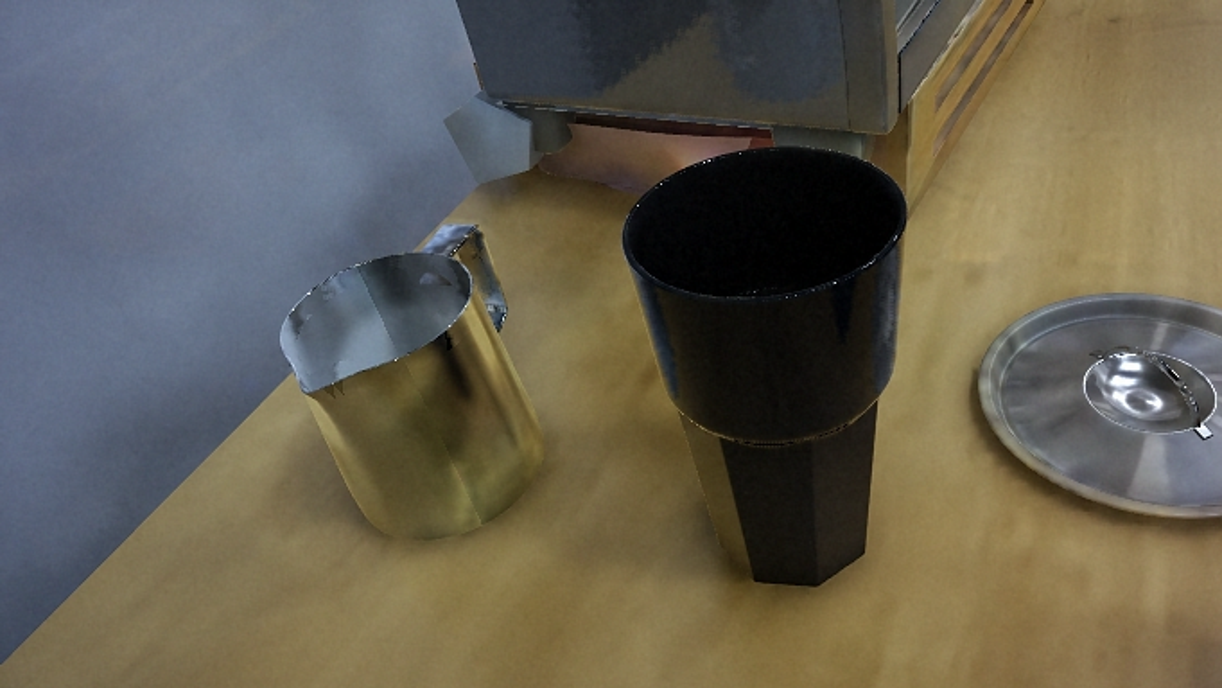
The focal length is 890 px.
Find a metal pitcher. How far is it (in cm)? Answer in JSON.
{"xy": [383, 381], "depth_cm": 29.2}
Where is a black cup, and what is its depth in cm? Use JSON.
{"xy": [811, 326], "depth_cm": 21.4}
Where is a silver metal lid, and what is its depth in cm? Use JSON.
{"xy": [1108, 408], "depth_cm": 33.5}
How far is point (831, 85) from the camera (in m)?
0.379
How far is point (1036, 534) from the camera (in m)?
0.302
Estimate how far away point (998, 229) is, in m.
0.436
